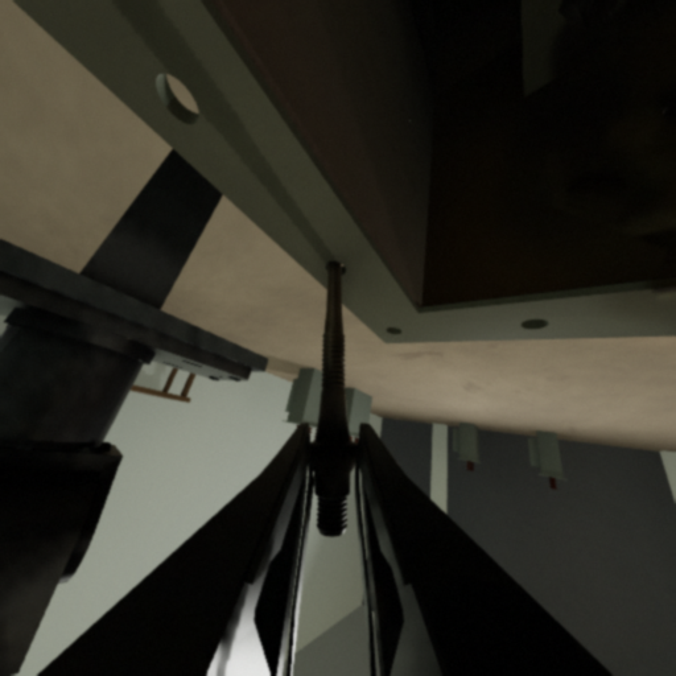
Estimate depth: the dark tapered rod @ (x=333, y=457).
about 84 mm
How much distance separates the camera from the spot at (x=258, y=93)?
about 62 mm
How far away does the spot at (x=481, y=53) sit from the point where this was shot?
about 223 mm
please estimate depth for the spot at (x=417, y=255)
about 147 mm
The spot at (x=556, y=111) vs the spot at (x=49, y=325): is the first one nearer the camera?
no
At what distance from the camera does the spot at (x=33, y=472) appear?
about 116 mm
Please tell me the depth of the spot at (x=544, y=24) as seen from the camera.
about 121 mm
